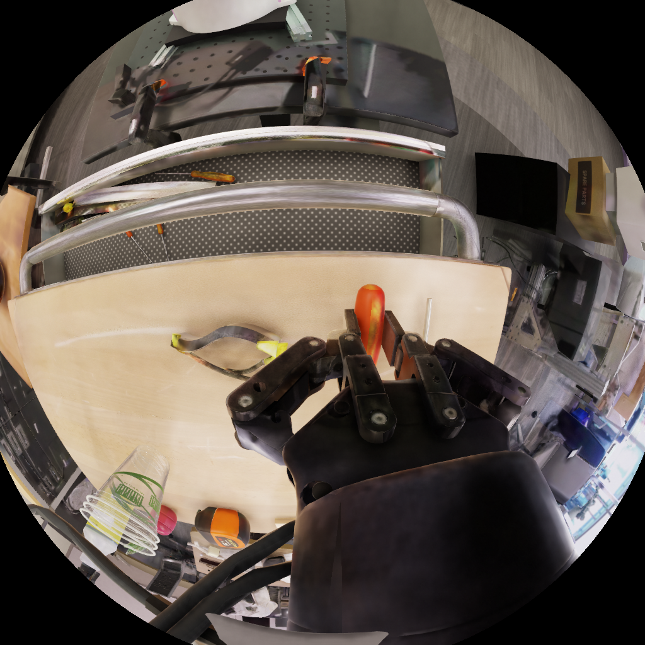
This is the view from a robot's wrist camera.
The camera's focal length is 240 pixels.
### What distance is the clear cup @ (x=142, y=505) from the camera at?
about 14.5 centimeters

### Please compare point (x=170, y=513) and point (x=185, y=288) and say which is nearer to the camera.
point (x=185, y=288)

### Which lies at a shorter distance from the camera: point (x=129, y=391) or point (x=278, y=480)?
point (x=129, y=391)

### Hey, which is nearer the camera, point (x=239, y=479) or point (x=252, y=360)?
point (x=252, y=360)

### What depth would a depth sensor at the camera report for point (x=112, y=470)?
about 24.0 centimeters

